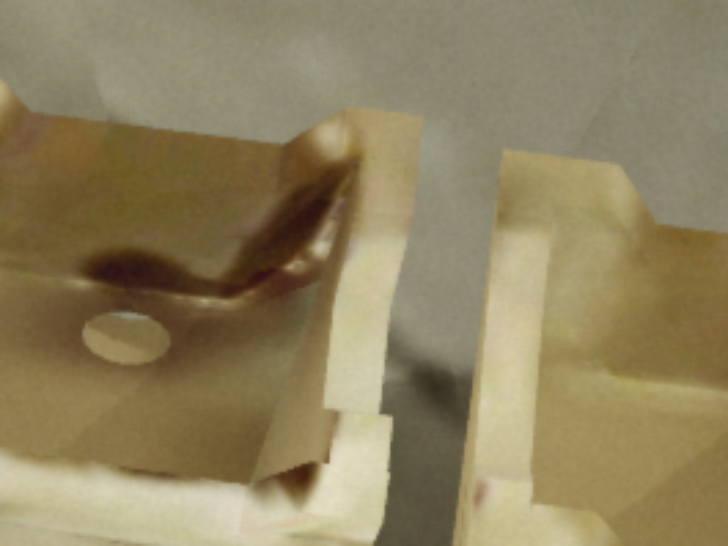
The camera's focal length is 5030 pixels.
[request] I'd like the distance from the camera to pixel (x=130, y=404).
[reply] Roughly 37.5 in from the viewpoint.
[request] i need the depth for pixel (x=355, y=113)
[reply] Roughly 34.7 in from the viewpoint.
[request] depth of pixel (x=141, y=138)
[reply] The camera is 35.0 in from pixel (x=141, y=138).
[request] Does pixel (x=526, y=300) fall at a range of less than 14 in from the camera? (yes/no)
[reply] no
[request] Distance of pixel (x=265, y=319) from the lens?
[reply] 36.3 in.
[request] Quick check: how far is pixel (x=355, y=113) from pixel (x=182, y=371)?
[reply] Roughly 3.3 in in a straight line.
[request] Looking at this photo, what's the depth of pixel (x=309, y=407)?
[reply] Roughly 35.2 in from the viewpoint.
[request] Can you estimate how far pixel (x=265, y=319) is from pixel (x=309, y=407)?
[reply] Roughly 1.4 in.
